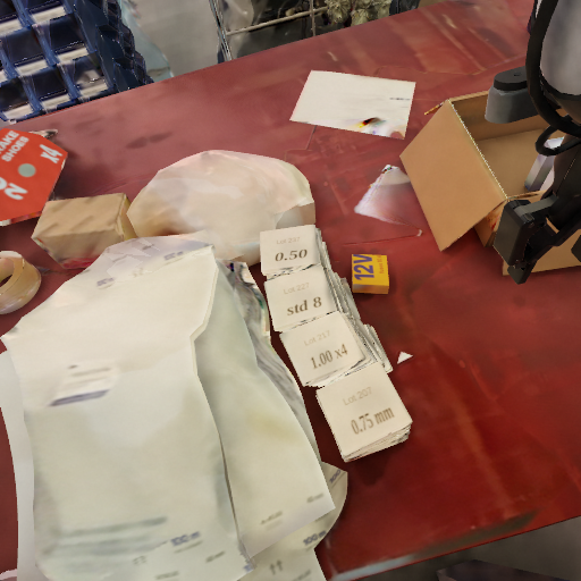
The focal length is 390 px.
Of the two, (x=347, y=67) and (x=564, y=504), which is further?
(x=347, y=67)

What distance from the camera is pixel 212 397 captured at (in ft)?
1.415

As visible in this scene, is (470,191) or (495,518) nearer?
(495,518)

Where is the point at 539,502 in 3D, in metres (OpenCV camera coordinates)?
(0.305, 0.259, 0.479)

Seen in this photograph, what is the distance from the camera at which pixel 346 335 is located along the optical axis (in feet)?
1.699

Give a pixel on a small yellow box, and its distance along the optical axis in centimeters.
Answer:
(373, 277), 64.2 centimeters

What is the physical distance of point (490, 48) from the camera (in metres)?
0.984

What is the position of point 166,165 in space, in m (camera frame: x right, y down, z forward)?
(-0.288, -0.290, 0.904)

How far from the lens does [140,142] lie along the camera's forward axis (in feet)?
3.155

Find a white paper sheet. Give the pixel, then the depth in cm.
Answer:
[385,111], 90.3 cm

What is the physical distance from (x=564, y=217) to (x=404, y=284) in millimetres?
345

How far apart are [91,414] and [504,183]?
0.777m

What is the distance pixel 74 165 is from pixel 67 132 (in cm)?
14.8

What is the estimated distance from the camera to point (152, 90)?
1079 millimetres

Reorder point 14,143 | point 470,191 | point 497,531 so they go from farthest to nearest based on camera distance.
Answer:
point 14,143 > point 470,191 > point 497,531

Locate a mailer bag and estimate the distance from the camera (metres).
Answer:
(119, 446), 0.401 metres

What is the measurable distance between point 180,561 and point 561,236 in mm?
461

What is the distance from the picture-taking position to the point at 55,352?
470mm

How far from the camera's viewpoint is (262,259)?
1.956 feet

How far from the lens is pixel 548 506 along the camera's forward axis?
0.475 metres

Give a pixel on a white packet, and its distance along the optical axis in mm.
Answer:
(291, 253), 595 mm
